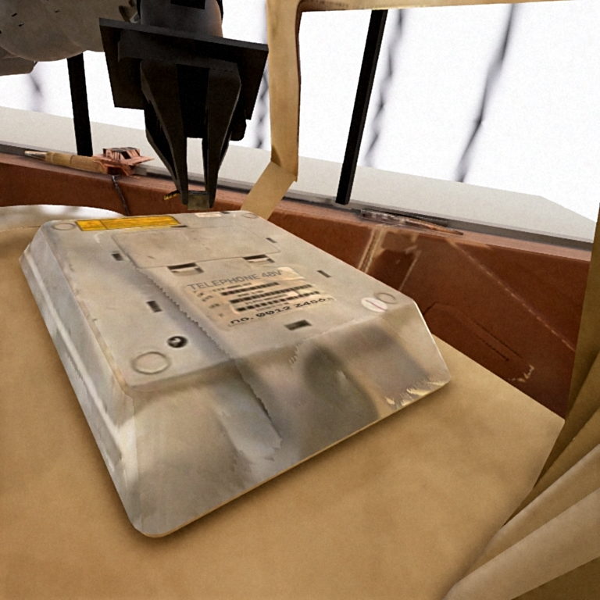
**how far away is the small grey connector located at (198,203) from the camera in this shot
A: 25.1 cm
B: 44.2 cm
C: 14.2 cm**
A

**How far away from the viewer does the surface at (252,191) sit?
A: 46.4 cm
B: 196.8 cm
C: 95.6 cm**
A

**Depth of the surface at (196,242) from the viewer?
A: 17.3 cm
B: 40.8 cm
C: 26.6 cm**
C

**Ranking the copper-pink electrical component located at (112,157) and the surface at (79,490) by distance from the camera, which comes out farther?
A: the surface at (79,490)
B: the copper-pink electrical component located at (112,157)**
B

**Is the surface at (587,326) more remote from the camera than the surface at (40,60)?
A: No
B: Yes**
A

**Of the surface at (480,558) and the surface at (62,341), which sits deeper in the scene?
A: the surface at (480,558)
B: the surface at (62,341)**
B

